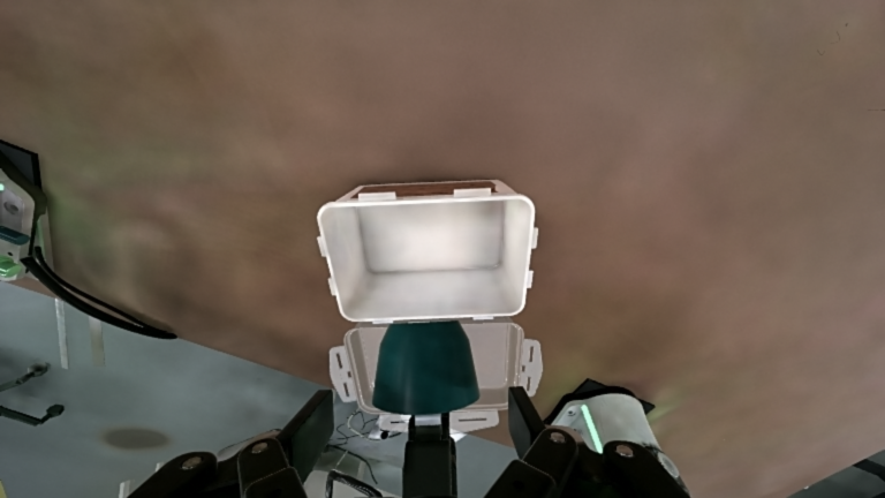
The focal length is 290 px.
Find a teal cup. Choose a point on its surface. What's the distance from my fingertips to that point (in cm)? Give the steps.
Where the fingertips would meet: pixel (423, 393), depth ≈ 15.2 cm
Teal cup: pixel (418, 378), depth ≈ 14.9 cm
Forward = object depth − fingertip depth = 14.9 − 15.2 = -0.3 cm
Right of the fingertips ≈ -0.3 cm
Down from the fingertips ≈ -0.9 cm
Straight-line distance = √(forward² + right² + down²) = √((-0.3)² + (-0.3)² + (-0.9)²) = 1.0 cm
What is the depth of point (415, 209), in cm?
39.3
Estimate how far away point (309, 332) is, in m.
0.488
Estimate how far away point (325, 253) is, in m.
0.305
